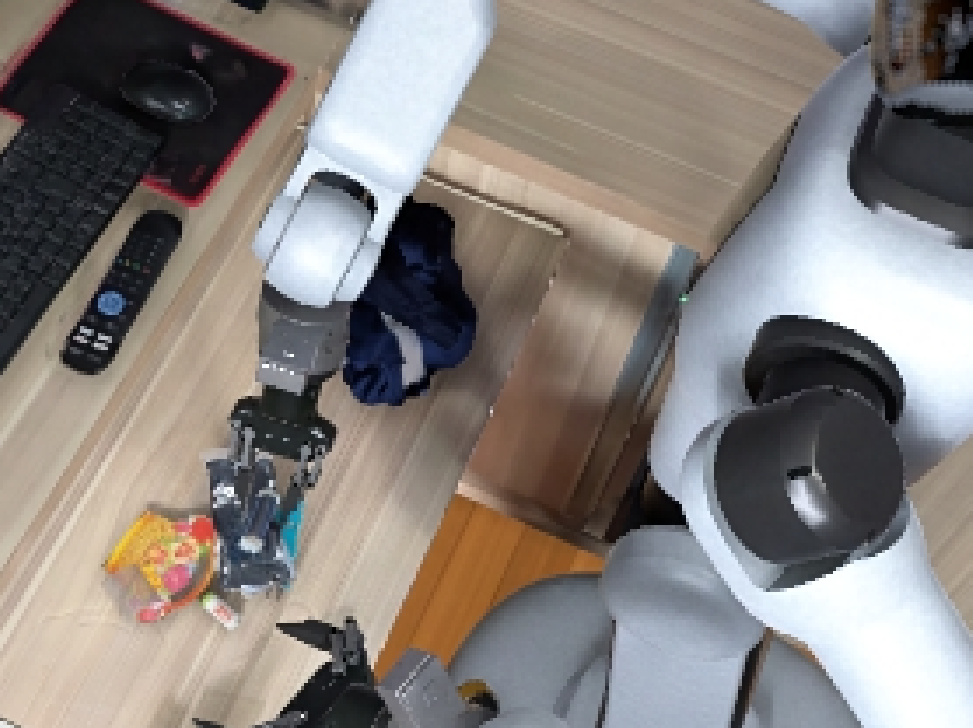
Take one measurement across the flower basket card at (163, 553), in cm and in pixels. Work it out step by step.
Actual span ≈ 9.7 cm
Endpoints: (140, 515), (192, 601)
Span in pixels = √((192 - 140)² + (601 - 515)²) = 100 px
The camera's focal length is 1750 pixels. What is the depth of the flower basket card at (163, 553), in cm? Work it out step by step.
Depth = focal length × actual span / span in pixels = 1750 × 9.7 / 100 = 169.8 cm
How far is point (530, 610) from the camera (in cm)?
215.6
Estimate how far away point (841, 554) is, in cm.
106.3
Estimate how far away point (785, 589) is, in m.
1.07
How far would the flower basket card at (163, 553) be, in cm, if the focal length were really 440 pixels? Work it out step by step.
Depth = focal length × actual span / span in pixels = 440 × 9.7 / 100 = 42.7 cm
